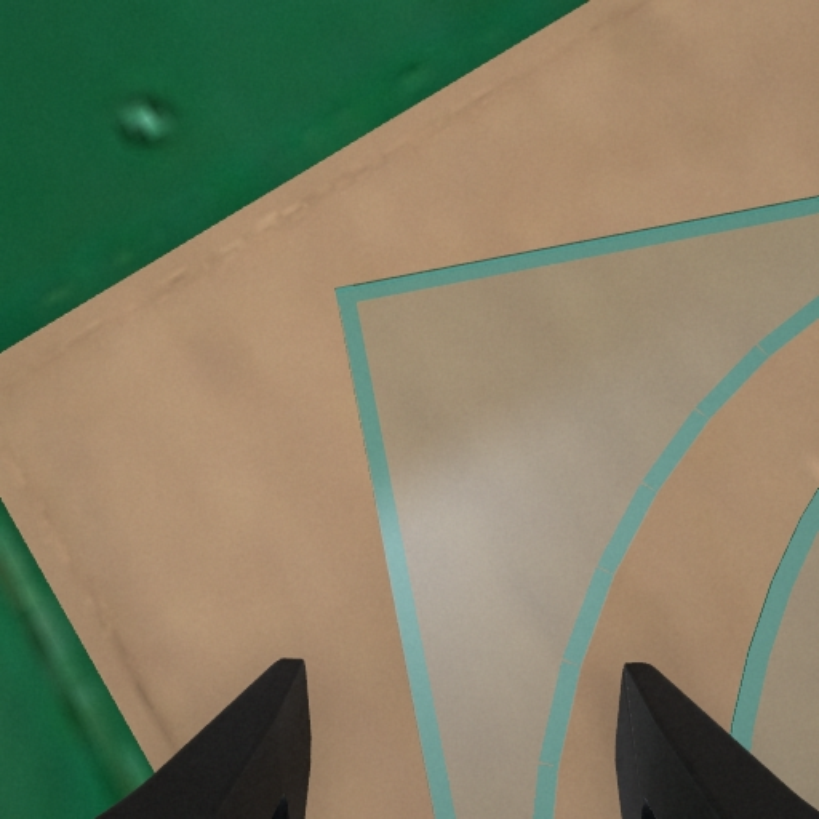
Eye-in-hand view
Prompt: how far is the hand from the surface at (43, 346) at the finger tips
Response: About 73 mm

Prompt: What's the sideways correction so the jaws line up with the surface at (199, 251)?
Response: Left by 37 mm

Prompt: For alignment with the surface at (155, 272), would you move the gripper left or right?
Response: Left

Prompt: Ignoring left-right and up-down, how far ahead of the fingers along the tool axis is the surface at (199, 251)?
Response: About 43 mm

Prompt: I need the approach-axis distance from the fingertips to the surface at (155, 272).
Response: About 41 mm

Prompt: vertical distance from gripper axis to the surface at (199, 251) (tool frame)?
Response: Up by 40 mm

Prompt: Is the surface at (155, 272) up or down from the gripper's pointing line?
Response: Up

